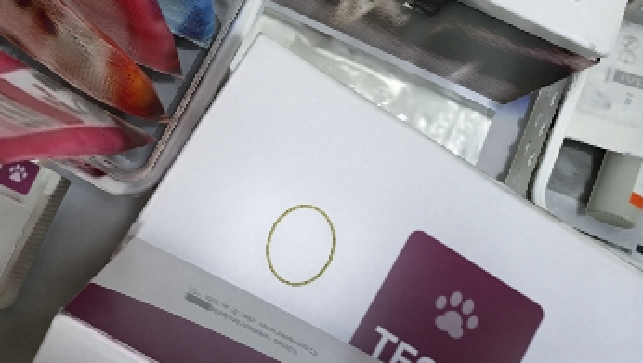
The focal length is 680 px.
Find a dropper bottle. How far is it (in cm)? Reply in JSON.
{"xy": [623, 192], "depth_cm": 33.4}
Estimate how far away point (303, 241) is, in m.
0.276
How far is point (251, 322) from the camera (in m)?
0.226
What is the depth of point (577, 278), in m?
0.279
